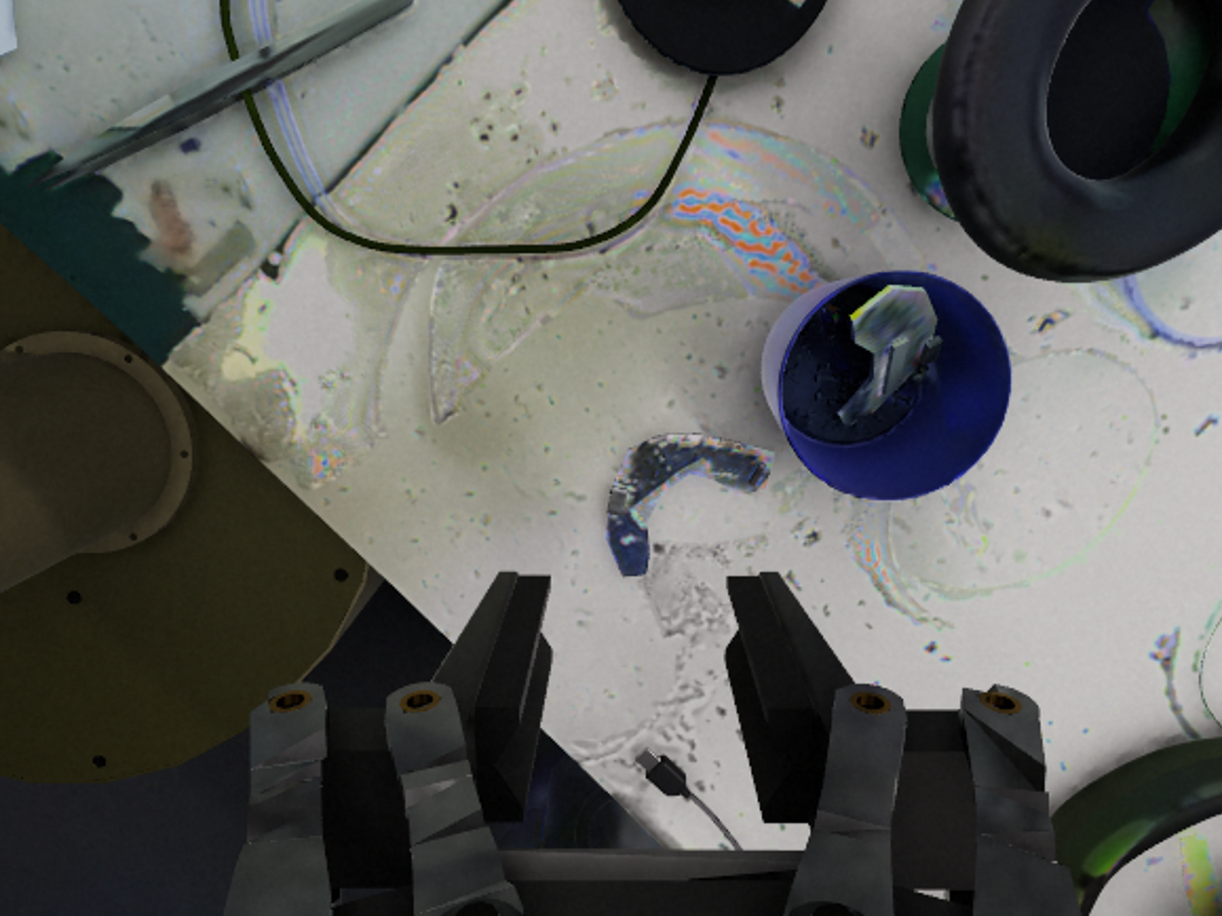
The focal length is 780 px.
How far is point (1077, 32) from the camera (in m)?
0.189
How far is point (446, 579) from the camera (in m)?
0.279
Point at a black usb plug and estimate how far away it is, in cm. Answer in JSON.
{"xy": [659, 777], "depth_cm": 28.6}
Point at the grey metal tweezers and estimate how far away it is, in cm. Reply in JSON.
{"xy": [87, 161], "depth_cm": 24.2}
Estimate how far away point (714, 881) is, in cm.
9.1
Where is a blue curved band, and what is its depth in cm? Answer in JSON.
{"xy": [663, 471], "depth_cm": 26.9}
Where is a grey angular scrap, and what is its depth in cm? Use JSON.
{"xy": [898, 353], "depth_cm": 23.1}
